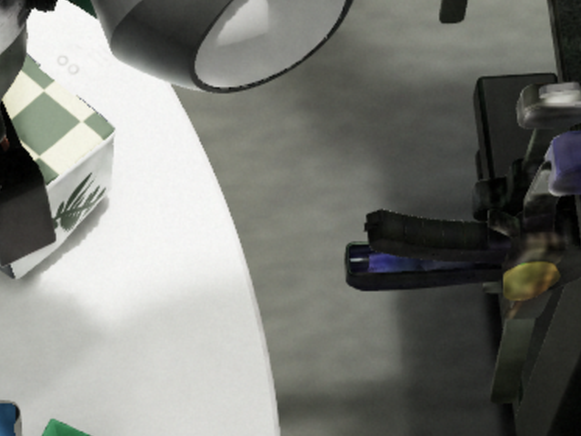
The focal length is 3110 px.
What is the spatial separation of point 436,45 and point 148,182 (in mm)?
909

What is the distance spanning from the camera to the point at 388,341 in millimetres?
2348

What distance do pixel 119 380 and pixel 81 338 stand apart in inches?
1.13

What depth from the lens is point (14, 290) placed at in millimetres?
1543

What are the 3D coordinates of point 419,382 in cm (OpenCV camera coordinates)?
(9.7, 12.3, 233.6)

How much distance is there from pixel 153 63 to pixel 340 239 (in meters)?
1.275

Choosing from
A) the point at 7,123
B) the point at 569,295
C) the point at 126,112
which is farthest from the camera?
the point at 569,295

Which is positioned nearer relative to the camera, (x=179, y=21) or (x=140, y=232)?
(x=179, y=21)

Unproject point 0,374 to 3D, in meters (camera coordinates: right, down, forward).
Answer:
(-0.142, 0.077, 1.525)

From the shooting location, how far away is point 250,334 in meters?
1.542

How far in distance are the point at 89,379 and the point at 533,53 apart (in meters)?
0.996

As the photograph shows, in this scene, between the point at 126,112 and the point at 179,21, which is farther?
the point at 126,112

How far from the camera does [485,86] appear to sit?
2306 mm

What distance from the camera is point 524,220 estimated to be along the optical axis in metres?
1.509

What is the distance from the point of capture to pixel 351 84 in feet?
7.985

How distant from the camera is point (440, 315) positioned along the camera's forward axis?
7.742 feet

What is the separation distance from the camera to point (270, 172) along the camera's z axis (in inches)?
94.41

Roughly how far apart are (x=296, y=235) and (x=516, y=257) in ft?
2.804

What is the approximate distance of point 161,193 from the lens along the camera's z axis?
1569 mm

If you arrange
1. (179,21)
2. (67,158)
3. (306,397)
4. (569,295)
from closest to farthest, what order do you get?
(179,21)
(67,158)
(569,295)
(306,397)

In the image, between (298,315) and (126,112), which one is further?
(298,315)

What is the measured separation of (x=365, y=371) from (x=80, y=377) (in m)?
0.826

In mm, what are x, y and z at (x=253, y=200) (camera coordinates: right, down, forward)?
(-29, -14, 2387)
